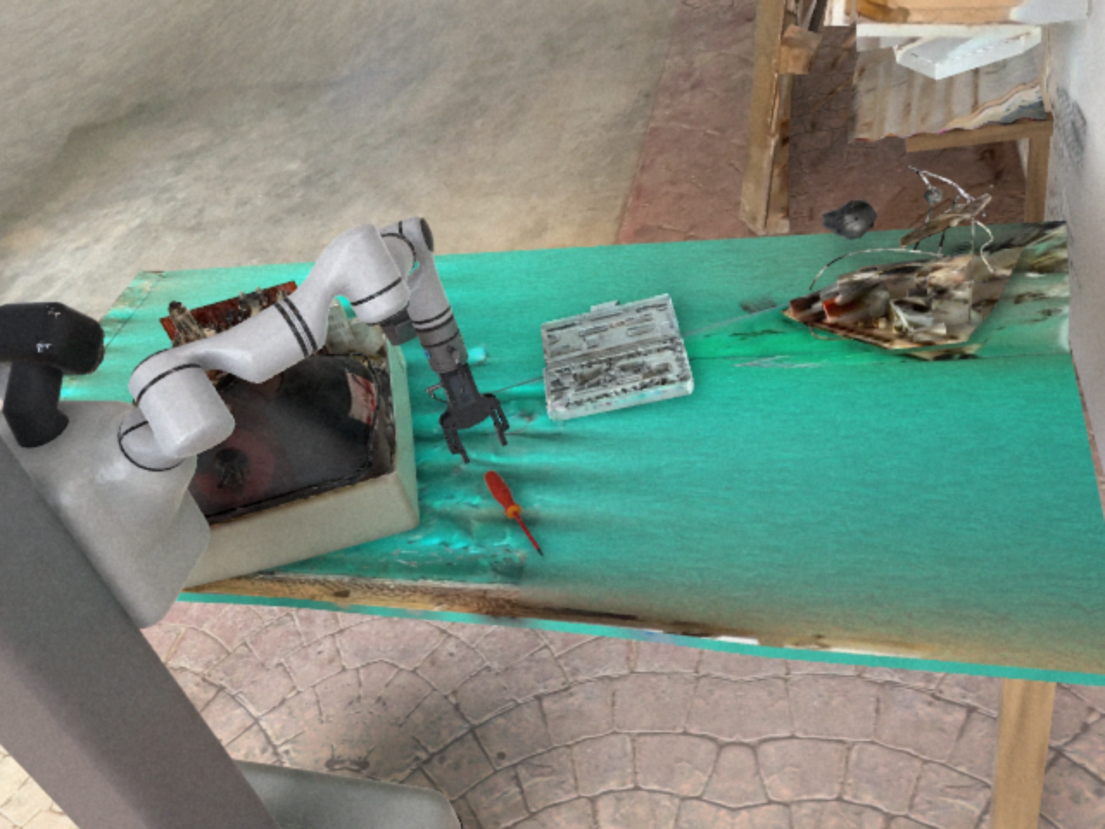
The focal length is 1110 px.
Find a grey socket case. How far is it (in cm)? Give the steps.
Location: (596, 344)
Edge pixels: (544, 369), (683, 341)
Size in pixels = sqrt((683 - 544)^2 + (369 - 341)^2) = 142 px
Physical size ≈ 23.7 cm
Depth = focal length * physical size / size in pixels = 1110 * 23.7 / 142 = 185.3 cm
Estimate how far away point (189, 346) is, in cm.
121.6
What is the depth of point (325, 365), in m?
1.820
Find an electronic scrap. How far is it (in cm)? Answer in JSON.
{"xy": [891, 296], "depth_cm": 180.1}
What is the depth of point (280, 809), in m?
1.931
